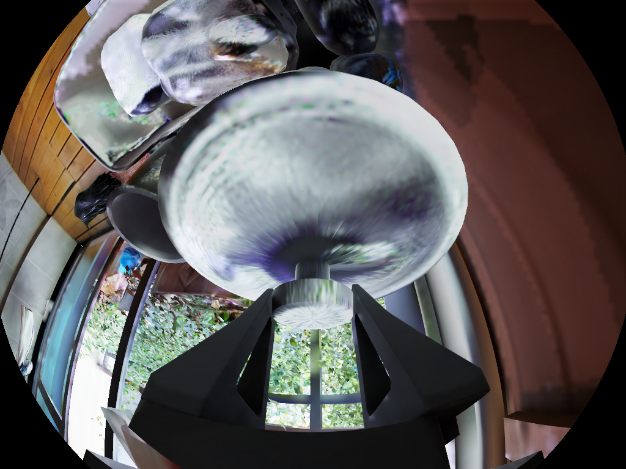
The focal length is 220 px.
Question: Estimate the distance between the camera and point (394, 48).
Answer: Around 0.190 meters

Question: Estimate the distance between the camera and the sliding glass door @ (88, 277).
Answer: Around 0.706 meters

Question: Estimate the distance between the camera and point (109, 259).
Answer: Around 0.701 meters

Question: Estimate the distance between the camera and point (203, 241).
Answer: Around 0.115 meters

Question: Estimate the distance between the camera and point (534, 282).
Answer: Around 0.086 meters

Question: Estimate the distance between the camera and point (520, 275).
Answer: Around 0.102 meters

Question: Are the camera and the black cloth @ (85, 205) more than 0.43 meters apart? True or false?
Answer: True

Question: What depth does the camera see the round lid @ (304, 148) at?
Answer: Around 0.076 meters

